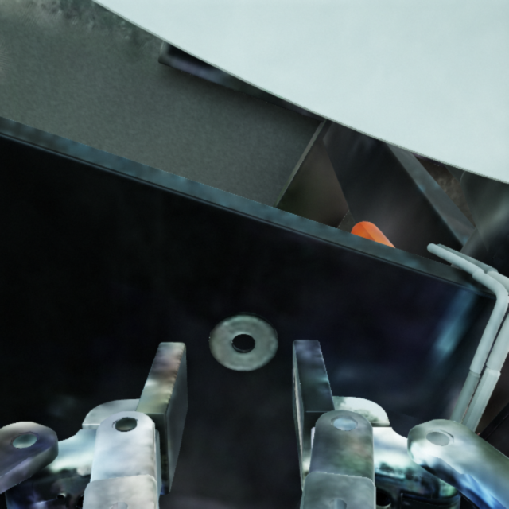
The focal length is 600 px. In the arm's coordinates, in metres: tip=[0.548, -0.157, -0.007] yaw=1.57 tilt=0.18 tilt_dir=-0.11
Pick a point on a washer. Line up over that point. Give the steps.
Washer: at (266, 342)
Where the gripper would land: (241, 353)
Error right in the image ≈ 0.007 m
Error up in the image ≈ 0.004 m
Image right, in the arm's axes = (cos(yaw), sin(yaw)) = (cos(1.57), sin(1.57)) = (0.001, 1.000)
Image up, in the arm's axes = (-sin(yaw), cos(yaw)) = (-1.000, 0.001)
Move = error right · image right + error up · image up = 0.007 · (0.001, 1.000) + 0.004 · (-1.000, 0.001) = (-0.004, 0.007) m
Target = tip + move = (0.548, -0.157) + (-0.004, 0.007) = (0.544, -0.150) m
Distance to move = √((-0.004)² + 0.007²) = 0.008 m
Lined up to begin with (within 0.02 m)? 0.008 < 0.02, so yes
